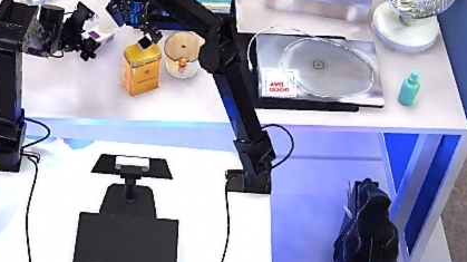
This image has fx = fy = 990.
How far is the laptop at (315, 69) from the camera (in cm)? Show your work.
Real span ≈ 33.1 cm
Opposite edges: (257, 66), (379, 74)
Span in the image = √((379 − 257)² + (74 − 66)²) = 122 px
Distance from the camera = focal length × real span / span in the image = 990 × 33.1 / 122 = 268.6 cm
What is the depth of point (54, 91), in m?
2.598
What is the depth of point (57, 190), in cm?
237.8
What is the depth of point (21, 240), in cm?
227.5
